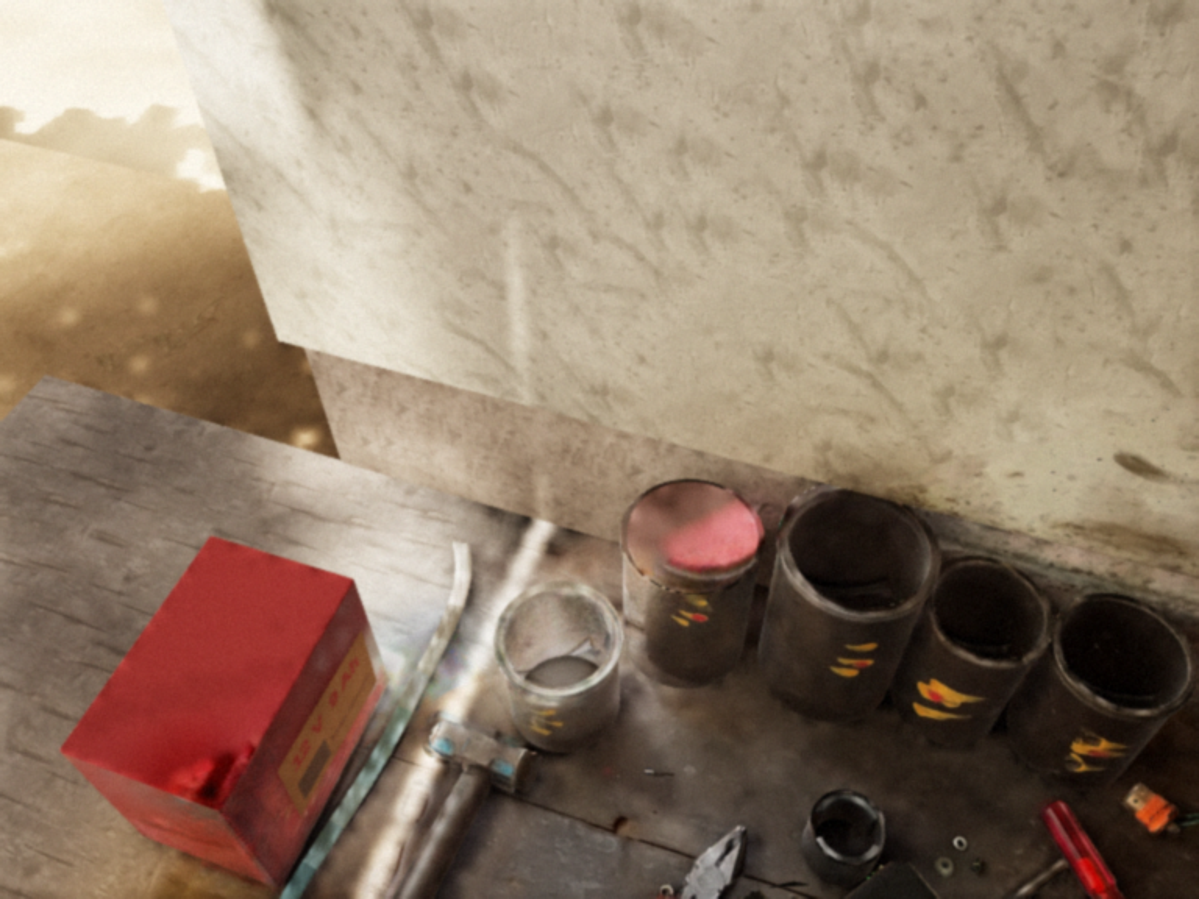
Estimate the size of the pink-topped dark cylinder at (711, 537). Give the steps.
Actual span ≈ 10.3 cm
Edges: (627, 537), (758, 537)
Apparent span = 758 - 627 = 131 px
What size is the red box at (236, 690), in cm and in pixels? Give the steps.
Actual span ≈ 24.3 cm
Edges: (159, 841), (303, 563)
Apparent span = √((303 - 159)² + (841 - 563)²) = 313 px
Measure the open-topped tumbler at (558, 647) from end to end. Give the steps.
Actual span ≈ 14.9 cm
Edges: (558, 580), (558, 751)
Apparent span = 751 - 580 = 171 px
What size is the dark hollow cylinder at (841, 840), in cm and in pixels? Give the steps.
Actual span ≈ 7.3 cm
Edges: (822, 879), (864, 796)
Apparent span = √((864 - 822)² + (879 - 796)²) = 93 px
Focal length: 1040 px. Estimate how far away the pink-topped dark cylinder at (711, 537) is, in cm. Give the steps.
Depth = focal length × actual span / apparent span = 1040 × 10.3 / 131 = 81.8 cm
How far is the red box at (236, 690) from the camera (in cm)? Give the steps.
Depth = focal length × actual span / apparent span = 1040 × 24.3 / 313 = 80.7 cm
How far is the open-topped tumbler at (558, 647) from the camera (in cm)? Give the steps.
Depth = focal length × actual span / apparent span = 1040 × 14.9 / 171 = 90.6 cm
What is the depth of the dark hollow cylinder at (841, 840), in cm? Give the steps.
Depth = focal length × actual span / apparent span = 1040 × 7.3 / 93 = 81.6 cm
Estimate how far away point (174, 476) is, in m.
1.094
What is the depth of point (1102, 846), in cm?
84.0
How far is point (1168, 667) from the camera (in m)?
0.822
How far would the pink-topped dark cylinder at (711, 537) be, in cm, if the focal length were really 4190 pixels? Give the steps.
Depth = focal length × actual span / apparent span = 4190 × 10.3 / 131 = 329.4 cm
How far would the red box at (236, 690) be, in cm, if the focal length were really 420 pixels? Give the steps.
Depth = focal length × actual span / apparent span = 420 × 24.3 / 313 = 32.6 cm
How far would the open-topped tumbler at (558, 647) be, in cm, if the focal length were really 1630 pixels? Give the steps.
Depth = focal length × actual span / apparent span = 1630 × 14.9 / 171 = 142.0 cm
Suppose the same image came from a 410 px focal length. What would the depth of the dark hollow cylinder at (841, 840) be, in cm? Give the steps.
Depth = focal length × actual span / apparent span = 410 × 7.3 / 93 = 32.2 cm
